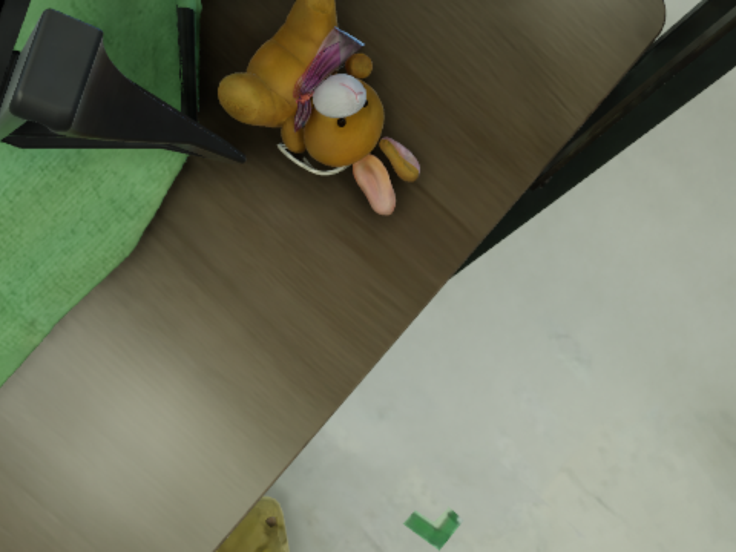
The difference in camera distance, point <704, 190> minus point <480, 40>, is seventy-nine centimetres.
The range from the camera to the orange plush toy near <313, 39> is twenty-four centimetres.
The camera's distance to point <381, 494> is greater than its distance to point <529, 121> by sixty-nine centimetres.
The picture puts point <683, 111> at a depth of one hundred seven centimetres.
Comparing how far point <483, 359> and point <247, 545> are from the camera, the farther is point <483, 359>.
